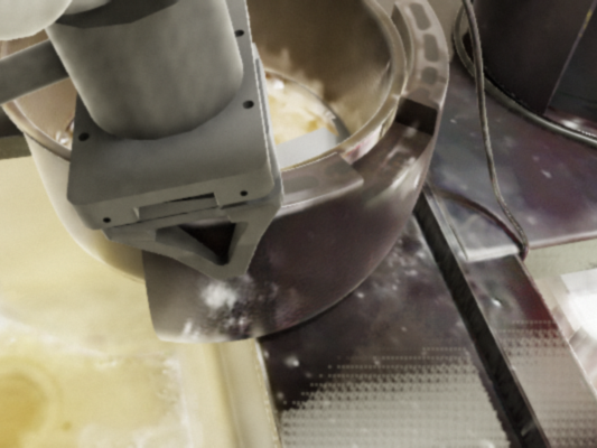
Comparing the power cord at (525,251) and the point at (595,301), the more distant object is the point at (595,301).
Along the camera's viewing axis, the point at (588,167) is 18.3 inches out.
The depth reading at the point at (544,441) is 13.4 inches.
